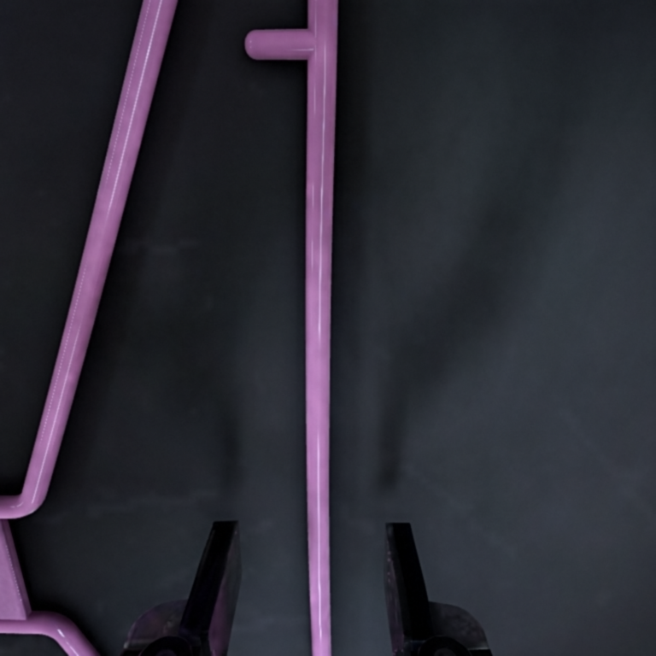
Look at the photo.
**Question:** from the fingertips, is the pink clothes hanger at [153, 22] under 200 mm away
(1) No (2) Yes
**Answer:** (2) Yes

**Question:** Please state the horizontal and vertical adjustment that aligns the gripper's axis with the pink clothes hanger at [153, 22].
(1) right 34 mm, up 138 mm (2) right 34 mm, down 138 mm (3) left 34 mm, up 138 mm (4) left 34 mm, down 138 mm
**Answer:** (3) left 34 mm, up 138 mm

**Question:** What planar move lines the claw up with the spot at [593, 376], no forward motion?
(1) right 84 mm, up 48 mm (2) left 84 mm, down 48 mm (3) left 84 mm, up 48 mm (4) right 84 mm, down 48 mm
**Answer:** (1) right 84 mm, up 48 mm

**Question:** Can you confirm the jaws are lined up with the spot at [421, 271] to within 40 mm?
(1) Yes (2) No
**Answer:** (2) No

